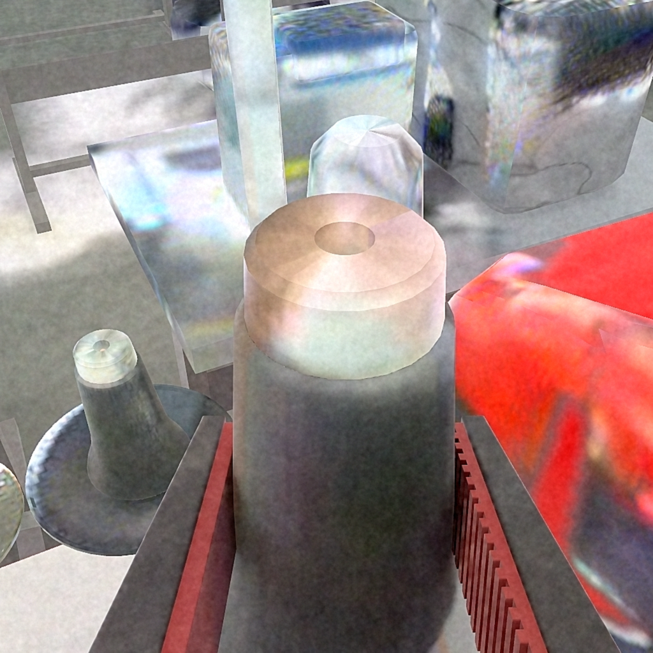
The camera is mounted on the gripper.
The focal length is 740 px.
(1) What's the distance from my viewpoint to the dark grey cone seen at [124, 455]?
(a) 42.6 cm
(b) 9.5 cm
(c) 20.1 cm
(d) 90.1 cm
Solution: (a) 42.6 cm
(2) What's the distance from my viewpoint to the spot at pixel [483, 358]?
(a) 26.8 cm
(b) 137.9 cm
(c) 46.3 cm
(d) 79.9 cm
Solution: (c) 46.3 cm
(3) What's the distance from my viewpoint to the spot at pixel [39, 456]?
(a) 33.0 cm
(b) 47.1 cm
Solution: (b) 47.1 cm
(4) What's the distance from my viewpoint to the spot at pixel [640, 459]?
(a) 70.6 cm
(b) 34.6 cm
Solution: (b) 34.6 cm
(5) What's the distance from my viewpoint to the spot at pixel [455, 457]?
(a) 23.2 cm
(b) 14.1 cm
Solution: (b) 14.1 cm
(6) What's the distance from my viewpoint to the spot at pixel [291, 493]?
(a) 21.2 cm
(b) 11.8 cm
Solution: (b) 11.8 cm
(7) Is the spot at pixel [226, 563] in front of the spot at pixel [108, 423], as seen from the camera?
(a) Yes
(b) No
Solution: (a) Yes
